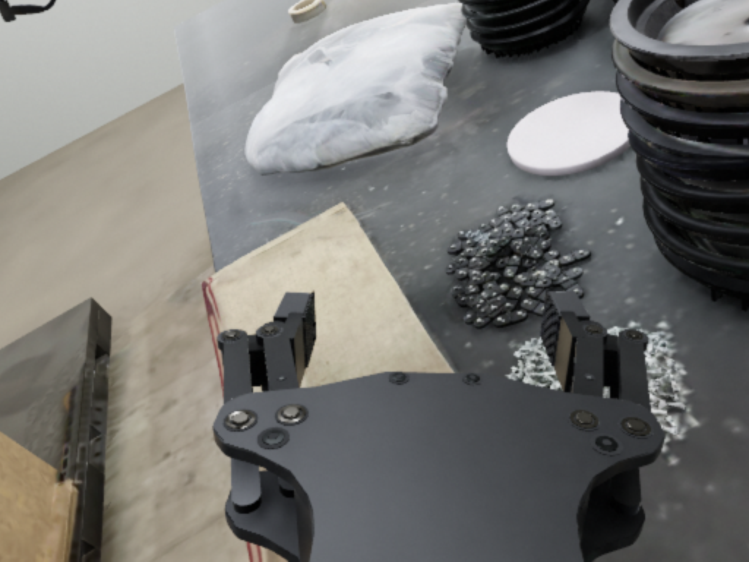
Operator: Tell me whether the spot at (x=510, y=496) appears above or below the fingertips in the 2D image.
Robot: below
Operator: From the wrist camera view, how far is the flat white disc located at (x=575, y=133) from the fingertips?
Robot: ~37.6cm
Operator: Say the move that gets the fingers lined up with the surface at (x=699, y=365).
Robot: right by 15.3cm; down by 9.4cm
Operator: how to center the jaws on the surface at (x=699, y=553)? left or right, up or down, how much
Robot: right by 12.2cm; down by 13.3cm
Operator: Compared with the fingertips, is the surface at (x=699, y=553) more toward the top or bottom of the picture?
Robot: bottom
